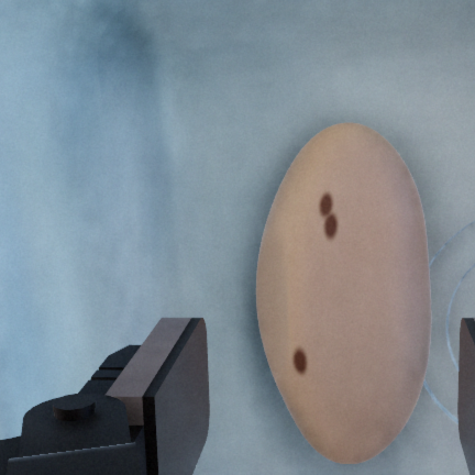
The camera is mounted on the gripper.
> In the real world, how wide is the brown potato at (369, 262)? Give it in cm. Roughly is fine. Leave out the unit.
4
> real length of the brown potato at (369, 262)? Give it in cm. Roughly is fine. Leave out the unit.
7
